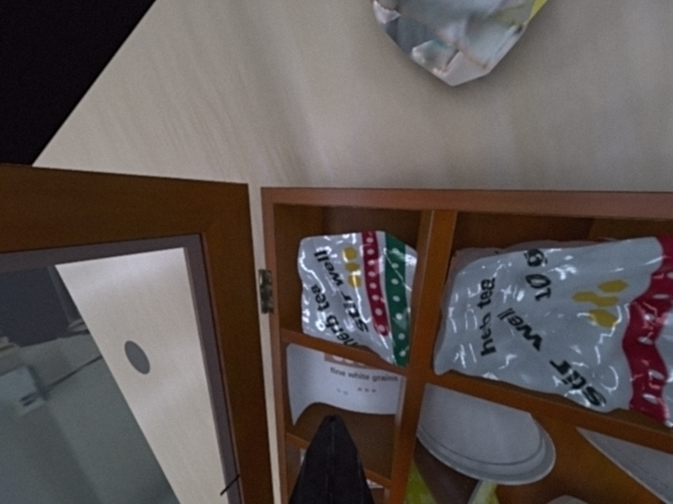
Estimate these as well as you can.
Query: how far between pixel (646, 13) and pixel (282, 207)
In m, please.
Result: 0.143 meters
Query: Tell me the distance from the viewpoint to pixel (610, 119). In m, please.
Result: 0.076 meters
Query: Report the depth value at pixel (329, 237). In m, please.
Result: 0.078 meters
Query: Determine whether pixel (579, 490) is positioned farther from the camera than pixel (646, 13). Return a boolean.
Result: True
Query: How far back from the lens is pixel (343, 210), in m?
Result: 0.115 meters
